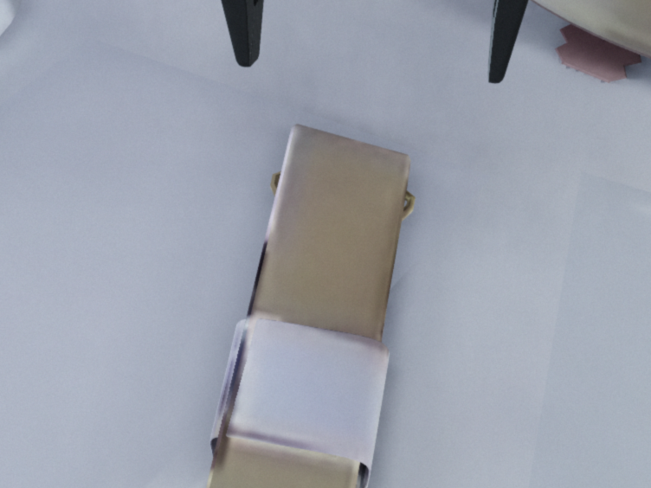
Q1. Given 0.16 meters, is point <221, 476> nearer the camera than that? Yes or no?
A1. No.

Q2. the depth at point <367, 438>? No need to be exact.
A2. The camera is 0.36 meters from point <367, 438>.

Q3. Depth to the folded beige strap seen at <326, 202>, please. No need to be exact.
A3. Around 0.40 meters.

